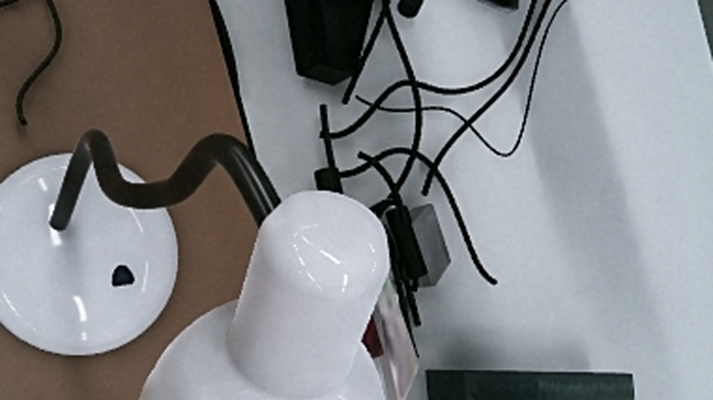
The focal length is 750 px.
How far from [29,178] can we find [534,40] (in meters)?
0.569

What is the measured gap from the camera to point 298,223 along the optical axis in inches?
9.62

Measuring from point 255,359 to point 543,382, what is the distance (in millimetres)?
499

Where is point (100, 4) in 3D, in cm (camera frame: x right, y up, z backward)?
(-19.7, 15.0, -57.4)

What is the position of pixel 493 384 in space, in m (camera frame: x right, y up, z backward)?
(0.120, -0.163, -0.668)

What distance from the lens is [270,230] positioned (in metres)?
0.246

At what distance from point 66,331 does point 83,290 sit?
30 millimetres

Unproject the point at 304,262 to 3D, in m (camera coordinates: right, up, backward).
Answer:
(-0.017, -0.020, -0.236)

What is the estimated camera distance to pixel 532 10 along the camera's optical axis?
0.869 m

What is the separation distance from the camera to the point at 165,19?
0.604 m

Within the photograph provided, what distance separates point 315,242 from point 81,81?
0.381 m

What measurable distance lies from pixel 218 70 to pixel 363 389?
15.42 inches

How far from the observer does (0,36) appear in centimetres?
52.6

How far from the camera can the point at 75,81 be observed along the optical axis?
1.807 feet

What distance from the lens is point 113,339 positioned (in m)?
0.518

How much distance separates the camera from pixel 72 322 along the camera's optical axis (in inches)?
19.53

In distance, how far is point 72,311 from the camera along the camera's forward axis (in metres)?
0.495
